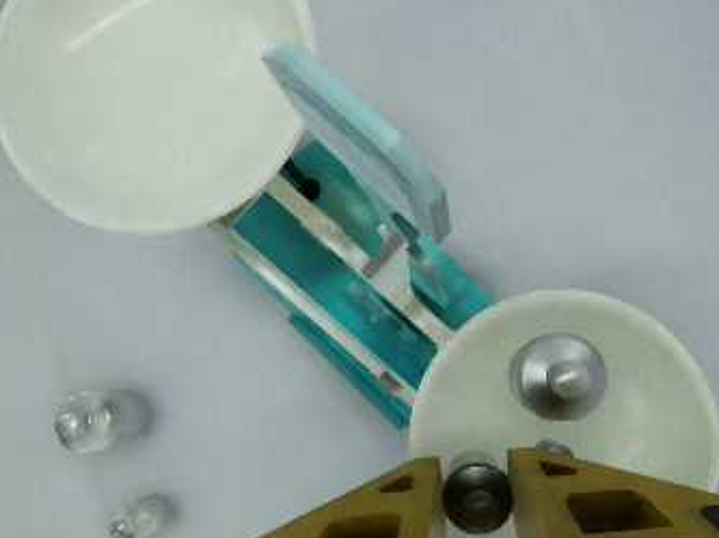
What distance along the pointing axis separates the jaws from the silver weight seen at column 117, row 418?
0.077 m
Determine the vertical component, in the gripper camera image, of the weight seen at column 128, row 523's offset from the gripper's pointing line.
down by 0.081 m
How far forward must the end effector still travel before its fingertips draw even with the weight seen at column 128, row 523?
0.055 m
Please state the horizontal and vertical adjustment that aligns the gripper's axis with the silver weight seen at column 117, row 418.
left by 0.126 m; down by 0.048 m
